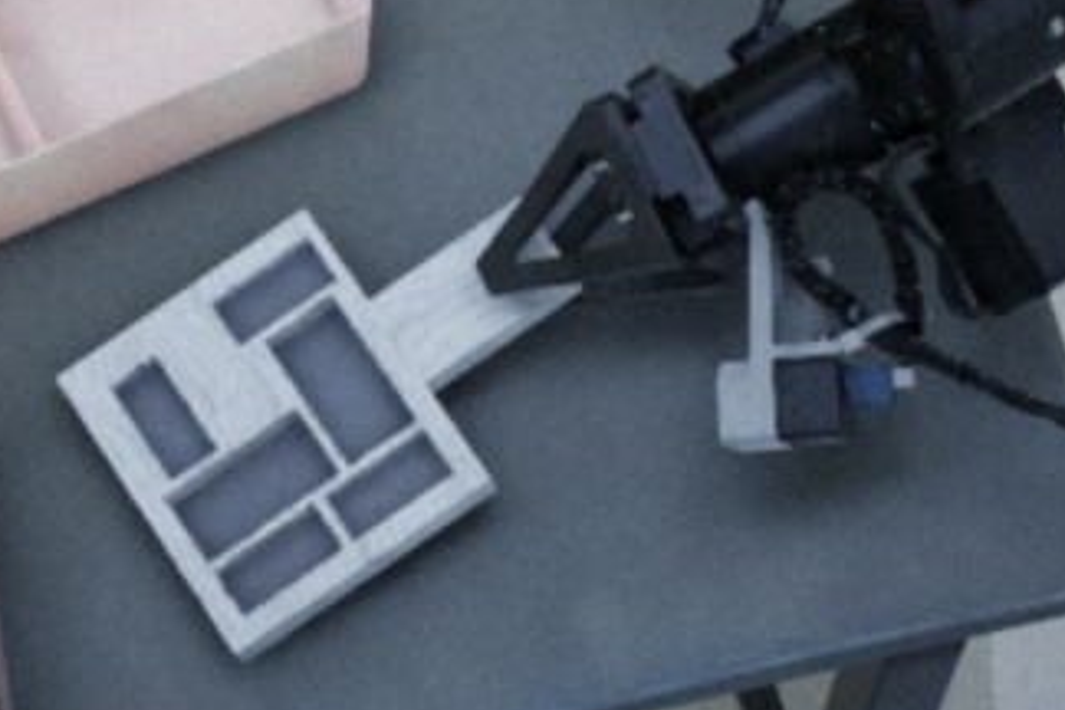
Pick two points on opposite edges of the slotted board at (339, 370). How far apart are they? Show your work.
True size ≈ 13.5 cm
Edges: (253, 243), (445, 525)
Size in the image = √((445 − 253)² + (525 − 243)²) = 341 px
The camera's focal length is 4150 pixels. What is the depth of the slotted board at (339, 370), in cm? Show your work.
Distance = focal length × true size ÷ size in the image = 4150 × 13.5 ÷ 341 = 164.3 cm
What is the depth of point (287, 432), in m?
1.584
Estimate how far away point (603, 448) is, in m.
1.597
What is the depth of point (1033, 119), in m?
1.491
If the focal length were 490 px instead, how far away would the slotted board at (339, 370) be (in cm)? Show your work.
Distance = focal length × true size ÷ size in the image = 490 × 13.5 ÷ 341 = 19.4 cm
